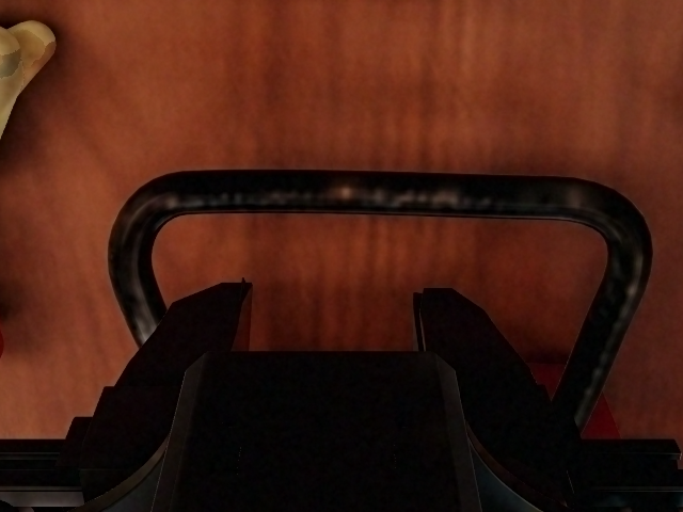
depth from camera for the drawer handle seen at x=599, y=347
Reply in plain English. Answer: The distance between the lens and the drawer handle seen at x=599, y=347 is 0.181 metres.
Say whether point x=175, y=397 sits closer to the lens than point x=227, y=26 does. Yes or no? Answer: Yes.
I'd like to know which is nearer the camera: point x=235, y=376 or point x=238, y=21. Reply in plain English. Answer: Of point x=235, y=376 and point x=238, y=21, the one in front from the camera's view is point x=235, y=376.
Depth of point x=413, y=66 from the viewer? Reply in plain English. Answer: In camera coordinates, point x=413, y=66 has a depth of 0.197 metres.
What's the 3D distance point x=175, y=397 to the drawer handle seen at x=599, y=347? Reply in plain English. Answer: The segment joining point x=175, y=397 and the drawer handle seen at x=599, y=347 has a length of 0.090 metres.
distance point x=227, y=26 and point x=2, y=472
Reply in plain English. Answer: Measured point to point, point x=227, y=26 and point x=2, y=472 are 0.105 metres apart.
Could you estimate how far point x=120, y=259 is from the camera? Reply in plain English. Answer: In this image, the depth of point x=120, y=259 is roughly 0.175 metres.
